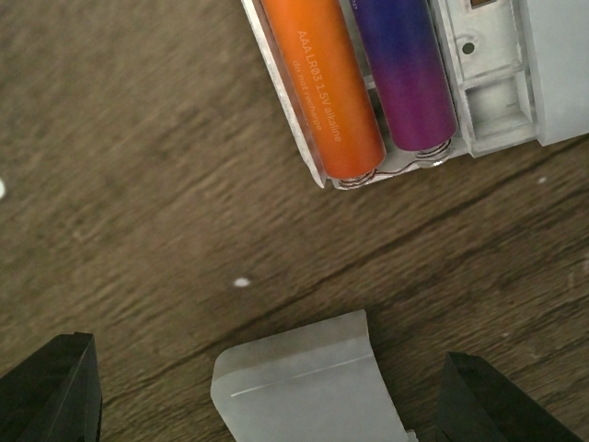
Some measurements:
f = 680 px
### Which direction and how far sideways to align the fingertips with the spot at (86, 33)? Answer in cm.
3.0 centimeters to the left to line up with the spot at (86, 33).

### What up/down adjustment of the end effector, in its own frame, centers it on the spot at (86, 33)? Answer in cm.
For the arm to point straight at the spot at (86, 33), its up/down shift in the gripper's own frame is 4.1 centimeters up.

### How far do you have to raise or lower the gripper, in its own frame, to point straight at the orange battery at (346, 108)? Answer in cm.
The TCP, moving up or down in the gripper frame to center on the orange battery at (346, 108), needs to go 3.5 centimeters up.

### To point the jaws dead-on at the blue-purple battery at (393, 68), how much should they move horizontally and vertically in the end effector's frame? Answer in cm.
To center the blue-purple battery at (393, 68) on the tool axis, the gripper moves 1.7 centimeters to the right and 4.1 centimeters up.

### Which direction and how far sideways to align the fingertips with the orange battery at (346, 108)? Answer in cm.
1.1 centimeters to the right to line up with the orange battery at (346, 108).

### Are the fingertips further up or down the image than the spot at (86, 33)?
The fingertips are further down in the image.

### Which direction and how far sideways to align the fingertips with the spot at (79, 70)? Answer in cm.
3.2 centimeters to the left to line up with the spot at (79, 70).

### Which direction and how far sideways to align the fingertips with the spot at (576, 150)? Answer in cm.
5.3 centimeters to the right to line up with the spot at (576, 150).

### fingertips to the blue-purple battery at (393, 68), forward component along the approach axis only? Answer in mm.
About 19 millimeters.

